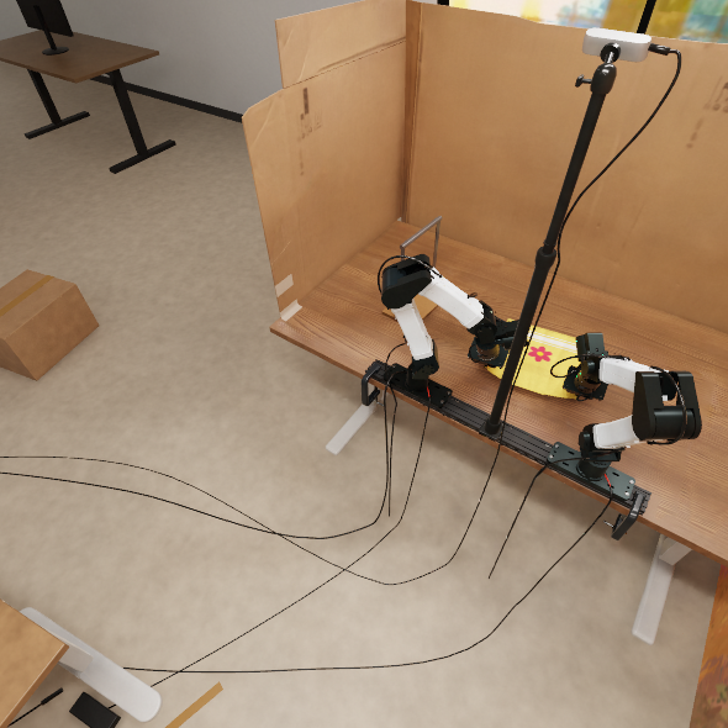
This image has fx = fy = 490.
Report the depth value at the power brick seen at <99, 718>. A rough figure will do. Answer: 1.5 m
how far away is the surface at <442, 212> from the camera in this shot
A rough figure will do. Answer: 1.9 m
Find out if the surface at <348, 428> is farther than 5 m from the camera
(yes/no) Answer: No
The surface at <416, 397> closer than 0.7 m to the lens? (yes/no) Answer: No
Tell me how far into the scene the surface at <436, 407> sits, measured from the camera. A rough figure will do. Answer: 1.4 m
Need the farther of the surface at <578, 221> and the surface at <550, 237> from the camera. Answer: The surface at <578, 221>
